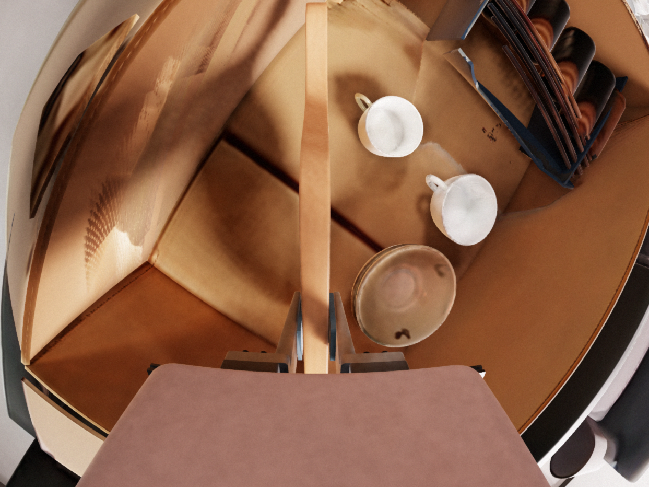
Range to the white teacup at column 463, row 206 (centimetres)? Roughly is fine. Answer in a sentence. Answer: From the lens, the white teacup at column 463, row 206 is about 39 centimetres away.
Tell me the distance from the camera to the tan bowl at column 390, row 310. (Unit: centimetres) Roughly is fine. Answer in a sentence. Answer: The scene depth at the tan bowl at column 390, row 310 is 37 centimetres.
From this vantage point, how far off is the wooden cutting board at column 312, row 244 (centimetres)? Roughly is fine. Answer in a sentence. Answer: The estimated depth of the wooden cutting board at column 312, row 244 from the camera is 14 centimetres.
Depth to the white cup at column 398, row 132, please. (Unit: centimetres) Roughly is fine. Answer in a sentence. Answer: The camera's distance to the white cup at column 398, row 132 comes out to 35 centimetres.
Need depth of the dark utensil holder at column 570, row 100 from the camera. (Unit: centimetres) Roughly is fine. Answer in a sentence. Answer: Looking through the camera, the dark utensil holder at column 570, row 100 is about 24 centimetres away.
For my depth test, please say which of the surface at column 302, row 431 and the surface at column 84, row 149 is the farther object. Answer in a sentence. Answer: Between the surface at column 302, row 431 and the surface at column 84, row 149, the object deeper in the scene is the surface at column 84, row 149.
Which one is more distant from the lens: the surface at column 33, row 222 or the surface at column 500, row 440? Answer in a sentence. Answer: Seen from the camera, of the surface at column 33, row 222 and the surface at column 500, row 440 the further one is the surface at column 33, row 222.
What is the depth value of the surface at column 60, row 228 (centimetres)? Roughly is fine. Answer in a sentence. Answer: The distance from the camera to the surface at column 60, row 228 is 11 centimetres.
